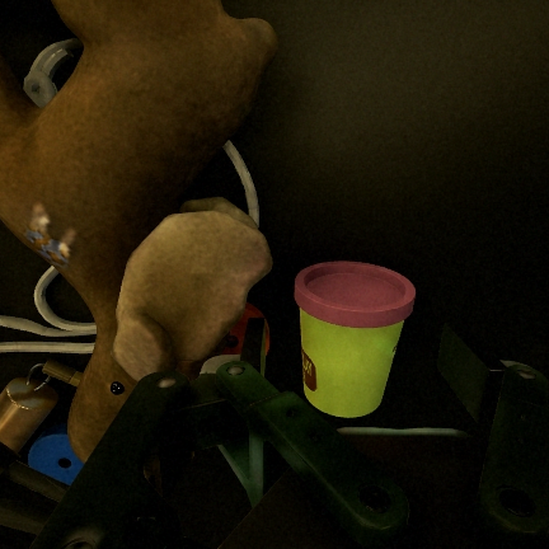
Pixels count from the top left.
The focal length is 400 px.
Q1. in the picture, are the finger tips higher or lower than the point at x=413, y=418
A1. Higher.

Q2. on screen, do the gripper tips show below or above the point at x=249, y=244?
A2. Below.

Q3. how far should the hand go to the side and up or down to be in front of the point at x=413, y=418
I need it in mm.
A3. 39 mm to the right / 63 mm down.

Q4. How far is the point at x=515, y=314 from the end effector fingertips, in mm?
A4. 88 mm.

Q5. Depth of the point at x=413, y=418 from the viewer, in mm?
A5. 214 mm.

